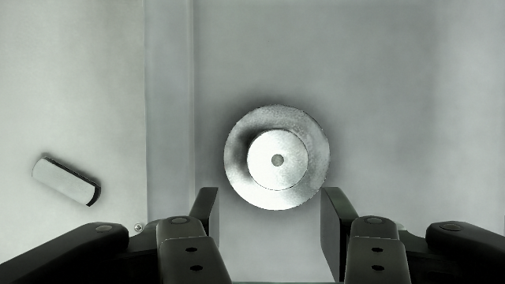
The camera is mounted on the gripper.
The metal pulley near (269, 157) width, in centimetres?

around 4.4cm

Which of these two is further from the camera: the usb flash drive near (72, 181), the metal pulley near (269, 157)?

the usb flash drive

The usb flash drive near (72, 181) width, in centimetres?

around 1.9cm

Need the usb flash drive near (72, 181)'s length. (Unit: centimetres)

around 5.5cm

